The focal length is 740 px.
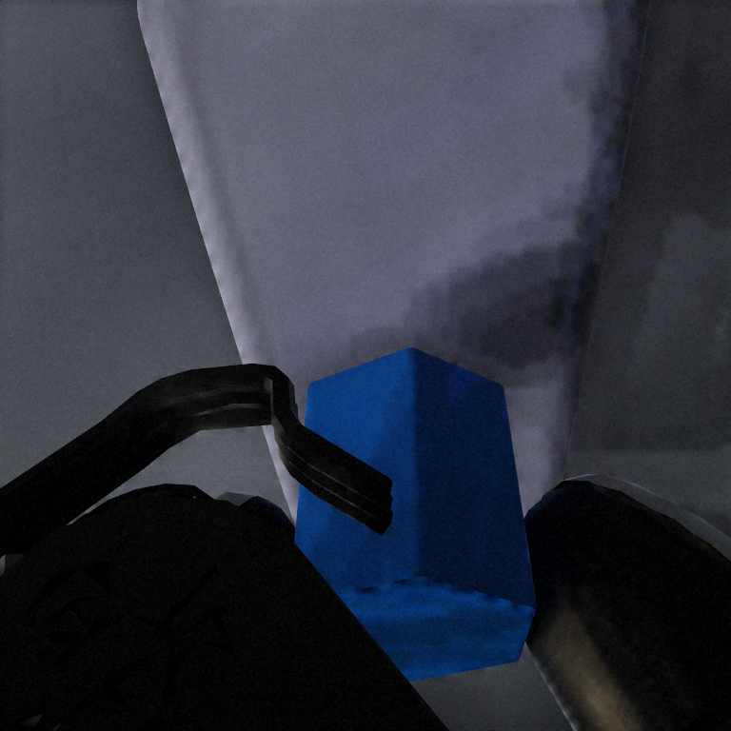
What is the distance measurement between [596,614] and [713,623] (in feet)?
0.041

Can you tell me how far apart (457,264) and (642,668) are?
6.2cm

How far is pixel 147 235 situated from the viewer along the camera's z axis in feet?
0.529

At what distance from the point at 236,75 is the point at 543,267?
0.054 meters

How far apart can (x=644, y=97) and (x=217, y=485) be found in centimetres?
16.3

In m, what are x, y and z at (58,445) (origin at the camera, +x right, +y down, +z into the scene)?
(-0.090, 0.024, 0.218)

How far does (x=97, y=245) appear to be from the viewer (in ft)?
0.535

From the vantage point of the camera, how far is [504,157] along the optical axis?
10.2 centimetres

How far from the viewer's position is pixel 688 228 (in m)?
0.159

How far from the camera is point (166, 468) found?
0.745 ft

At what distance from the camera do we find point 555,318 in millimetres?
125

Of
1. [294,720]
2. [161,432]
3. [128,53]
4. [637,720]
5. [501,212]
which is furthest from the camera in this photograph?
[128,53]

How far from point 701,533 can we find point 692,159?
8.6 centimetres

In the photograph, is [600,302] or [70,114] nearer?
[70,114]

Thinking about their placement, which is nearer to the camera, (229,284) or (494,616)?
(494,616)

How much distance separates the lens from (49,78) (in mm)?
135

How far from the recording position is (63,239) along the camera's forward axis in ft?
0.532

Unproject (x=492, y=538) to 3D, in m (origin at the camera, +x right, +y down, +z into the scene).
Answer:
(0.015, 0.021, 0.090)

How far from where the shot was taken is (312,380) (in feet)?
0.448

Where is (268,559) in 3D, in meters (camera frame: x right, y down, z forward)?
(-0.004, 0.007, 0.028)

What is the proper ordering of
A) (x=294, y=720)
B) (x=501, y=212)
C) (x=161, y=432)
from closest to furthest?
(x=294, y=720), (x=161, y=432), (x=501, y=212)

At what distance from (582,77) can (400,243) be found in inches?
1.34

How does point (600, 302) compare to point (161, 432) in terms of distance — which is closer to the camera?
point (161, 432)
